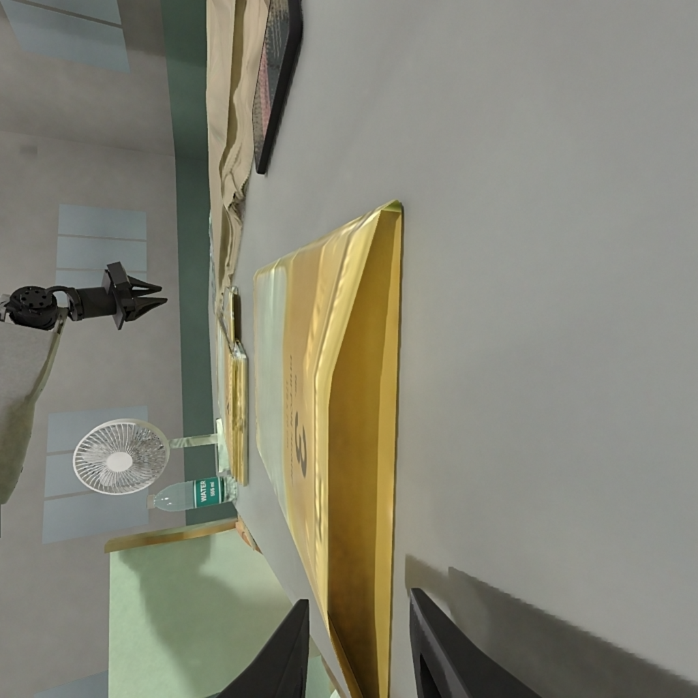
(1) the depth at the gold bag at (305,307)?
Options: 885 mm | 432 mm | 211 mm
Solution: 211 mm
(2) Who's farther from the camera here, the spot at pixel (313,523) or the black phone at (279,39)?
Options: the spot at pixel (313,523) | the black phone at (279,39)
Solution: the black phone at (279,39)
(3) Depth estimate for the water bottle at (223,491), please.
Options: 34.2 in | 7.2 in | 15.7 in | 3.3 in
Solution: 34.2 in
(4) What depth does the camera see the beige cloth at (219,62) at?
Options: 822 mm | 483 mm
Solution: 483 mm
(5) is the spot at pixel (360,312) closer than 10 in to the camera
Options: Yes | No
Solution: Yes
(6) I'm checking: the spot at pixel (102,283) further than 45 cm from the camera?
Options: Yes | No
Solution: Yes
